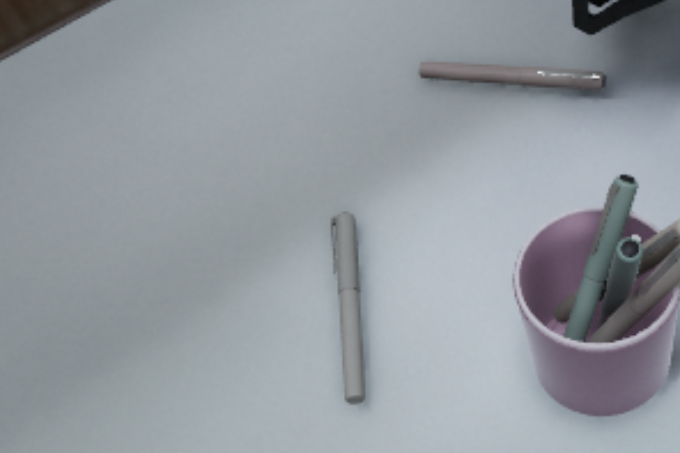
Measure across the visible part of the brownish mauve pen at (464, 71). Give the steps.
Physical size ≈ 7.7 cm
Edge pixels: (418, 68), (519, 75)
Size in pixels = √((519 - 418)² + (75 - 68)²) = 101 px
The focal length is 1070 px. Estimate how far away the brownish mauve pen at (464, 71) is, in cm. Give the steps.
Distance from the camera = focal length × physical size / size in pixels = 1070 × 7.7 / 101 = 81.6 cm
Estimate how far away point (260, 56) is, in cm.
83.5
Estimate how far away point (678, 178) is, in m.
0.727
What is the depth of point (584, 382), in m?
0.594
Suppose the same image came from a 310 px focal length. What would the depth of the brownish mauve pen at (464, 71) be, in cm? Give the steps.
Distance from the camera = focal length × physical size / size in pixels = 310 × 7.7 / 101 = 23.6 cm
